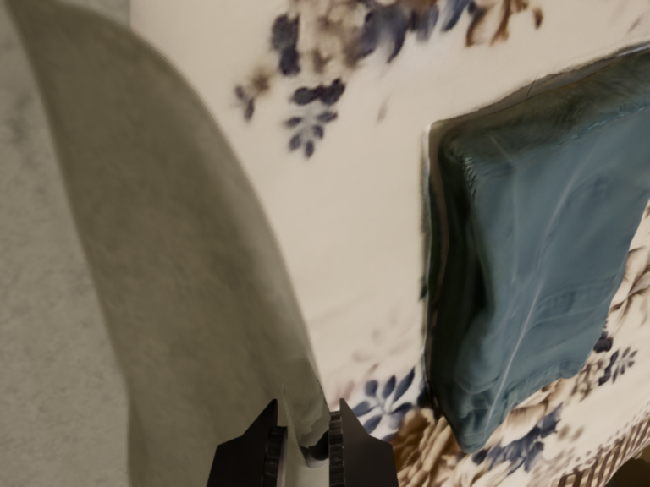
Of the folded blue jeans at x=544, y=287 and the surface at x=485, y=101, the one nearer the lens is the surface at x=485, y=101.
Of the surface at x=617, y=104 and the surface at x=222, y=14, the one nearer the lens is the surface at x=222, y=14.
Of the surface at x=401, y=292 and the surface at x=193, y=34, the one nearer the lens is the surface at x=193, y=34.
The range from the camera to the surface at x=487, y=333 is 19.4 inches.
The distance between the lens and the surface at x=353, y=293 is 18.7 inches.
The estimated distance from the folded blue jeans at x=544, y=287 to the surface at x=353, y=293 is 7.5 inches.
Measured in 3D, the distance from the surface at x=193, y=34 to the surface at x=222, y=14 is 0.7 inches.
